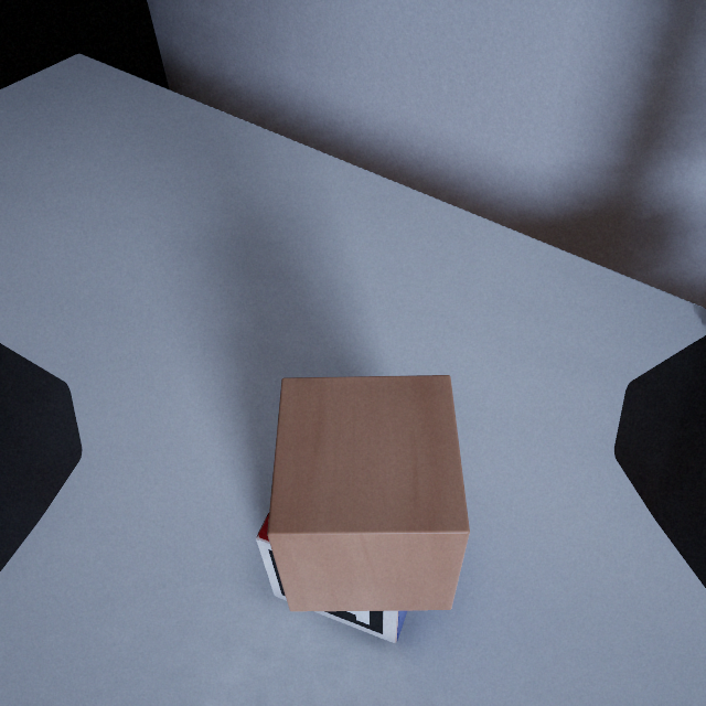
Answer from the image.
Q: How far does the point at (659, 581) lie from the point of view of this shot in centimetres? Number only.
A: 20
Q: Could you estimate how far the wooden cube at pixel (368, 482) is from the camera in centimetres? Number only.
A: 13
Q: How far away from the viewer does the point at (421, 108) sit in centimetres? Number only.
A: 45
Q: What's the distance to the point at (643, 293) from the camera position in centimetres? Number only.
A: 28
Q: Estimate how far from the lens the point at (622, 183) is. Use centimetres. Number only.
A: 40
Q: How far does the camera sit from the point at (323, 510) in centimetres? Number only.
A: 13
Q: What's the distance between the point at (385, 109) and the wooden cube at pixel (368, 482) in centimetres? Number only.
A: 40
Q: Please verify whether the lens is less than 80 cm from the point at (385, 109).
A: yes
